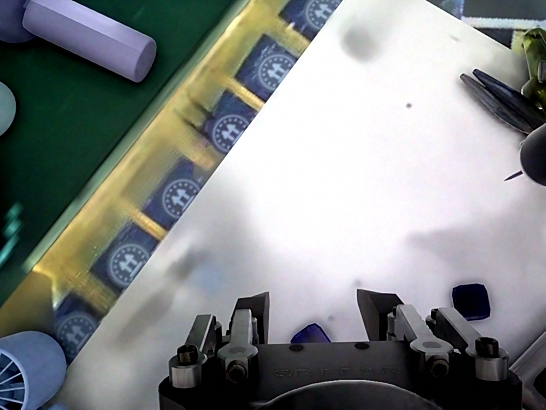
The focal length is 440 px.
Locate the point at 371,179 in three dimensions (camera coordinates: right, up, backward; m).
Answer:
(0.073, 0.019, -0.329)

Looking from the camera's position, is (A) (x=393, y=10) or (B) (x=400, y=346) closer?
(B) (x=400, y=346)

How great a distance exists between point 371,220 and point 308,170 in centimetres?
6.0

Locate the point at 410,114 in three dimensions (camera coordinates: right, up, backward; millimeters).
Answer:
(104, 69, -336)

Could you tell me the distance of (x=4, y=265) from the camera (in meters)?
0.34

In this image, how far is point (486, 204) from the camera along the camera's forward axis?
1.055ft

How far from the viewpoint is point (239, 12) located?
362mm

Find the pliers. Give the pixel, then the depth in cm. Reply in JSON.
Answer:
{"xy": [523, 108], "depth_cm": 31.6}

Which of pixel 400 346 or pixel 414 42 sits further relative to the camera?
pixel 414 42

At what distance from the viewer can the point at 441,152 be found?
330mm

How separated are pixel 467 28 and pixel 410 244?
0.18 m

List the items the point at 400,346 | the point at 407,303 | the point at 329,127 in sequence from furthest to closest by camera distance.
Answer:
the point at 329,127, the point at 407,303, the point at 400,346

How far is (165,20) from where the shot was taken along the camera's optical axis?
36.4 centimetres

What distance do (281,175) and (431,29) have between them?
16.5 centimetres

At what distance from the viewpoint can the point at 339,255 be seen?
321mm

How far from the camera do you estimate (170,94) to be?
35.3 centimetres

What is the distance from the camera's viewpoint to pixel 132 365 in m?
0.32

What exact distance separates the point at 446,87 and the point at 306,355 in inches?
10.87
